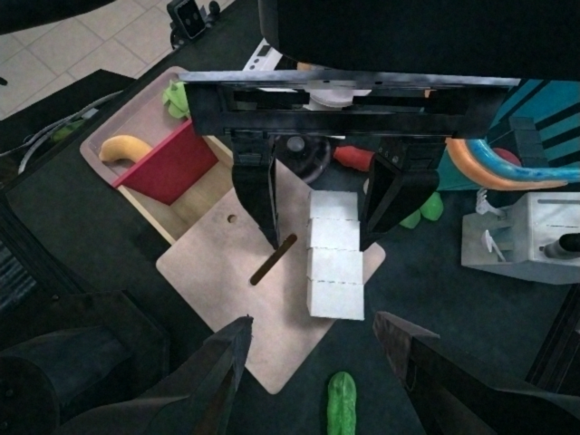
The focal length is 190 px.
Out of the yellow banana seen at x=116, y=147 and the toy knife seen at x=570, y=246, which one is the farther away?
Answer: The yellow banana.
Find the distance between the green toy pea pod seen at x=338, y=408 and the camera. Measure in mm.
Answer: 217 mm.
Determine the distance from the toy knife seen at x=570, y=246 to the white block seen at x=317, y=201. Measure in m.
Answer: 0.178 m.
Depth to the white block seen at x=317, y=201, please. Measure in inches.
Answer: 5.6 in.
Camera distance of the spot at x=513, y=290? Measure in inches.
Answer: 10.6 in.
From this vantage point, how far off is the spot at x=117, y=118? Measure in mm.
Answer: 316 mm.
